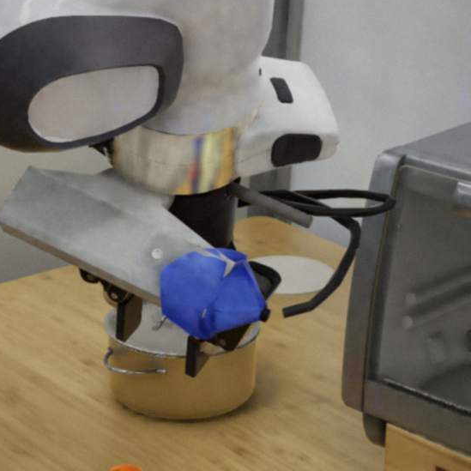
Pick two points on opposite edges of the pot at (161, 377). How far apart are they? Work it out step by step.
Real size ≈ 11.2 cm
Edge pixels: (109, 379), (254, 372)
Apparent size = √((254 - 109)² + (379 - 372)²) = 145 px
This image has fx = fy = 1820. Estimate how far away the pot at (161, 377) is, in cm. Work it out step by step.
Distance = focal length × real size / apparent size = 1820 × 11.2 / 145 = 140.6 cm
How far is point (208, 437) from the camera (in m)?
1.350
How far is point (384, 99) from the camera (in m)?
1.705
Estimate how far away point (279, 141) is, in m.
1.002
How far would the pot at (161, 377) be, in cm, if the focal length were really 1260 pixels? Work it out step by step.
Distance = focal length × real size / apparent size = 1260 × 11.2 / 145 = 97.3 cm
